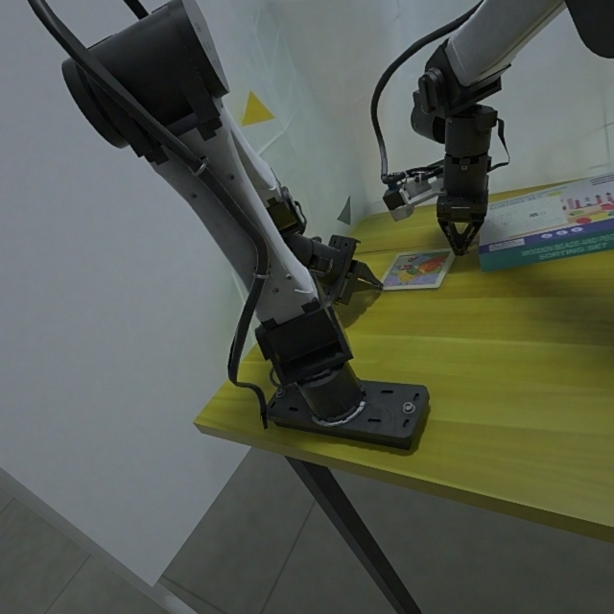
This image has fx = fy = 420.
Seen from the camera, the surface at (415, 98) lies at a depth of 0.60 m.
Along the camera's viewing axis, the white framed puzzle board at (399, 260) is 0.74 m out.
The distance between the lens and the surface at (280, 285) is 0.39 m.
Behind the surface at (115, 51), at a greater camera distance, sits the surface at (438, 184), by 0.35 m.
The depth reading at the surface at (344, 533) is 0.75 m.
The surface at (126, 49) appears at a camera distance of 0.27 m.
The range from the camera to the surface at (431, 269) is 0.67 m.
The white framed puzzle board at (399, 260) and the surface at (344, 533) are 0.49 m apart.
